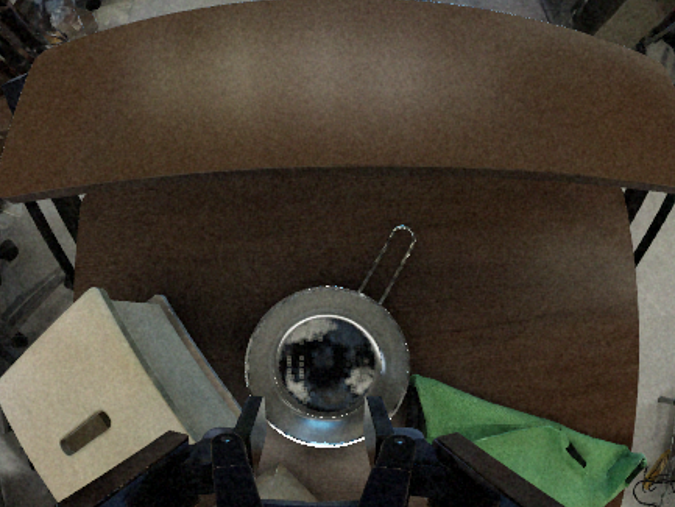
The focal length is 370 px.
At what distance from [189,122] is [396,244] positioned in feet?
0.672

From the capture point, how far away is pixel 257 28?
0.737ft

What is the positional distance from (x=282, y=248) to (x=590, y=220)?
33.4 centimetres

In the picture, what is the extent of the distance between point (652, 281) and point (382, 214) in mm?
1416

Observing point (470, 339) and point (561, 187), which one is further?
point (561, 187)

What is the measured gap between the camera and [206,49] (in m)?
0.221

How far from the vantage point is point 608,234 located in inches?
13.45

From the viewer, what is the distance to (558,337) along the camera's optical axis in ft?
1.052

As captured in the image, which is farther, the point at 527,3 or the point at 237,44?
the point at 527,3

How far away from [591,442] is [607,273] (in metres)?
0.184

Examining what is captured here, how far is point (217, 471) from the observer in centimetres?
8.9

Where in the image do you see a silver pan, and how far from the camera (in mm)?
[367,350], 313 mm

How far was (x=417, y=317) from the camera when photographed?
1.050ft

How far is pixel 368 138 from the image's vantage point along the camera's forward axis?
20.9 cm

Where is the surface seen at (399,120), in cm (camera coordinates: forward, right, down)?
(21.2, 3.8, -8.1)

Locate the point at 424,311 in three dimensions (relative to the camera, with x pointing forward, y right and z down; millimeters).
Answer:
(321, 79, 52)

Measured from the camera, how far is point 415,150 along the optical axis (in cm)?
20.9
